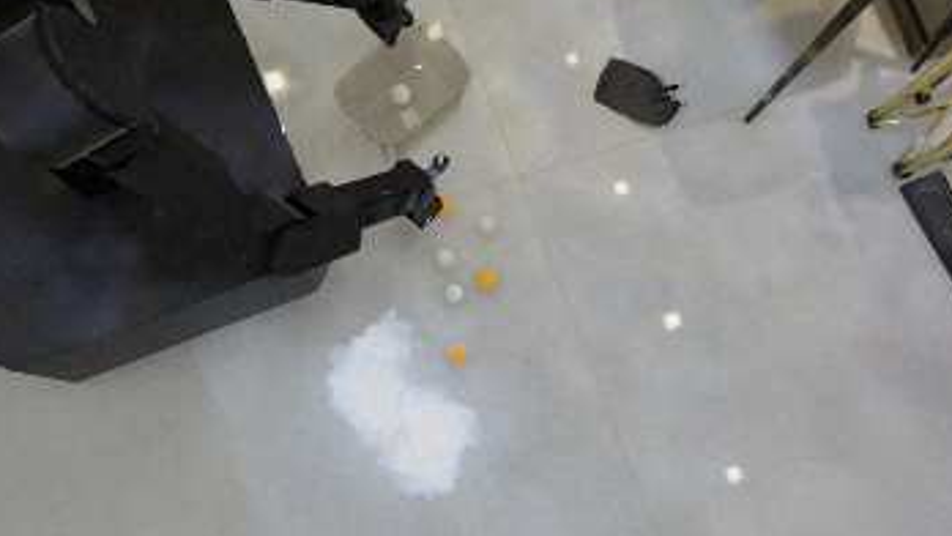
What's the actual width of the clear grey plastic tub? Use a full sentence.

Width-wise, the clear grey plastic tub comes in at 0.26 m.

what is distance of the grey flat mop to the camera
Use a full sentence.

The estimated depth of the grey flat mop from the camera is 1.59 m.

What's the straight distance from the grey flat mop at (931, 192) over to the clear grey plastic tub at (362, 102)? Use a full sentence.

As the crow flies, the grey flat mop at (931, 192) to the clear grey plastic tub at (362, 102) is 1.33 m.

